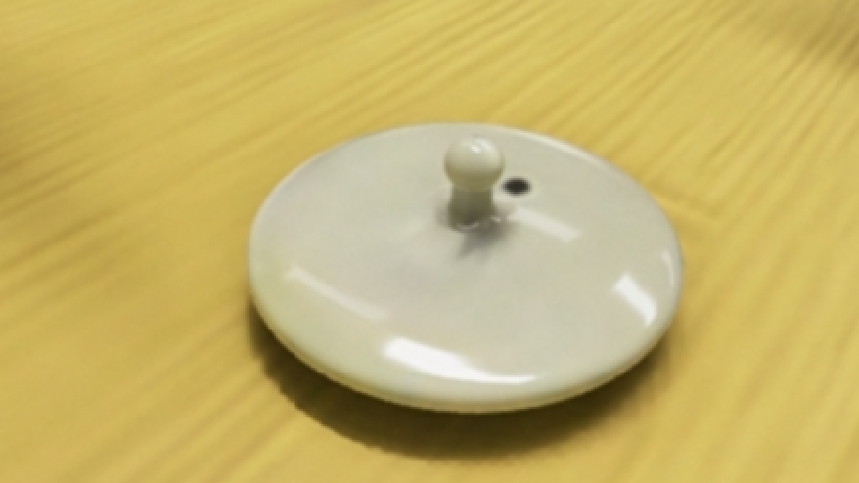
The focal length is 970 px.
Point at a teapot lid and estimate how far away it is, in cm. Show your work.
Location: (451, 292)
Endpoints: (246, 266), (682, 266)
Size in the image = 682 - 246 = 436 px
True size ≈ 5.5 cm
Distance from the camera = focal length · true size / size in the image = 970 · 5.5 / 436 = 12.2 cm
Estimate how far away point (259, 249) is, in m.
0.121
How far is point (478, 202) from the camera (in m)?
0.123
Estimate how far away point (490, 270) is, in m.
0.118
